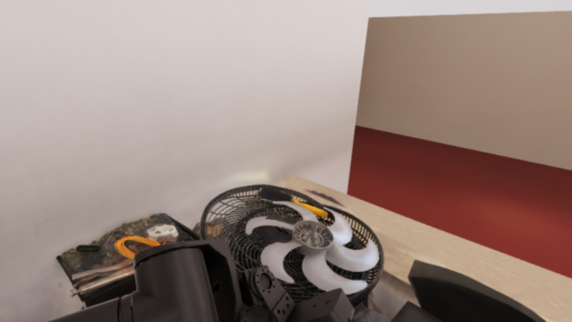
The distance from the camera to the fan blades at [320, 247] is 32 inches.
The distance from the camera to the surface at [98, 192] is 32 inches.
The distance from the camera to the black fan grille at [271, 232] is 34 inches.
